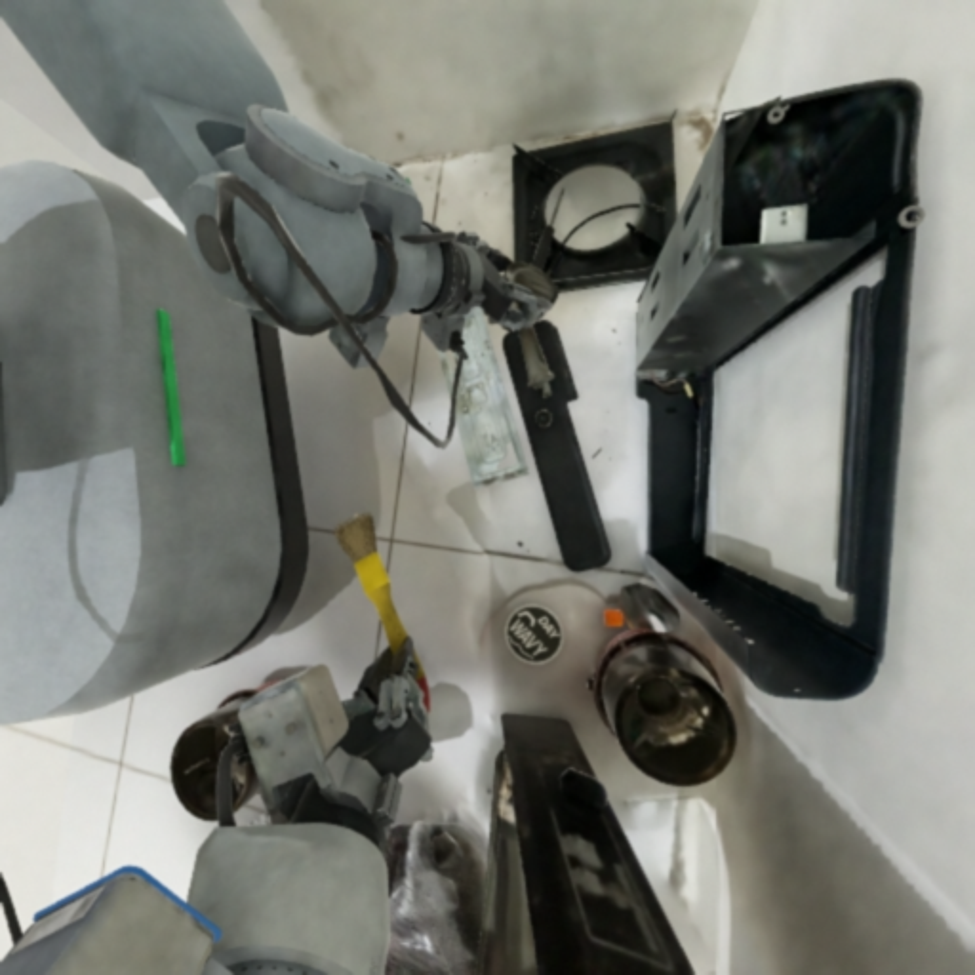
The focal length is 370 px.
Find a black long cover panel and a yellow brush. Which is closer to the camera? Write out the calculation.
Black long cover panel: pixel (583, 541), depth ≈ 47.7 cm
Yellow brush: pixel (366, 555), depth ≈ 36.1 cm
Comparison: 36.1 < 47.7
Answer: yellow brush
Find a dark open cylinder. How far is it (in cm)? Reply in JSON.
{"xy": [673, 688], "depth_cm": 38.2}
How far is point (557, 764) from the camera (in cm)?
37.7
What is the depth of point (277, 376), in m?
0.506
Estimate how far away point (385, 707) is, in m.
0.239
